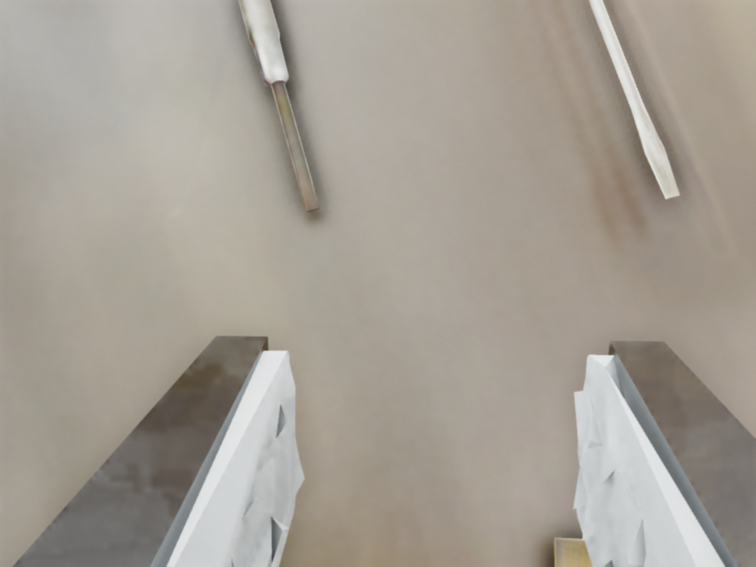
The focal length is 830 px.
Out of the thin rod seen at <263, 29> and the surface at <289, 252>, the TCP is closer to the surface at <289, 252>.
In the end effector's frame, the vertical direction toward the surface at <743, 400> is down.
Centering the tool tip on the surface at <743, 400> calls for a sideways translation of 4.8 cm to the right.
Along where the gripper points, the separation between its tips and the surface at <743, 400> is 5.6 cm.
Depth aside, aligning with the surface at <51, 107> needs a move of 6.3 cm to the left and 2.0 cm up.
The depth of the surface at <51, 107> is 13.7 cm.
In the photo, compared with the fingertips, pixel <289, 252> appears higher.
